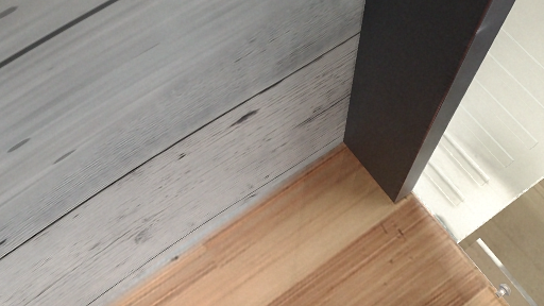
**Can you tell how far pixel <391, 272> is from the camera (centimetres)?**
around 32.7 cm

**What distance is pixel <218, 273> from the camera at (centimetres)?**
around 33.1 cm

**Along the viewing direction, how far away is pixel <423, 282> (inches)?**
around 12.8 in

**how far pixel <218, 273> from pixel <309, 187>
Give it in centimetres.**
around 7.1 cm

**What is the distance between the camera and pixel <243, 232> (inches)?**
around 13.4 in

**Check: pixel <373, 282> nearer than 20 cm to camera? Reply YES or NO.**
NO

